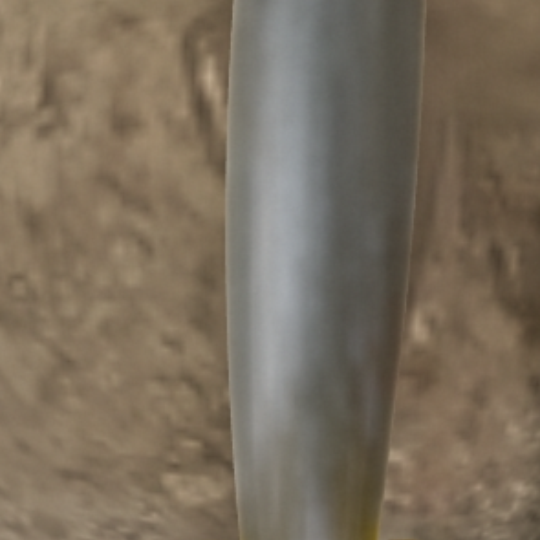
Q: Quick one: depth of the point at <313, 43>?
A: The camera is 1.9 inches from the point at <313, 43>.
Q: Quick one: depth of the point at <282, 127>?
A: The camera is 2.0 inches from the point at <282, 127>.
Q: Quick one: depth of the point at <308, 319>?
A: The camera is 2.1 inches from the point at <308, 319>.
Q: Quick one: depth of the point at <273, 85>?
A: The camera is 2.0 inches from the point at <273, 85>.
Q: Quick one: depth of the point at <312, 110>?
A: The camera is 1.9 inches from the point at <312, 110>.
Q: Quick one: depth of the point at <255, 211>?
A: The camera is 2.1 inches from the point at <255, 211>.
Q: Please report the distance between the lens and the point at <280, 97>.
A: Looks like 2.0 inches.
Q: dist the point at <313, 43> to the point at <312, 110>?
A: Looks like 0.3 inches.
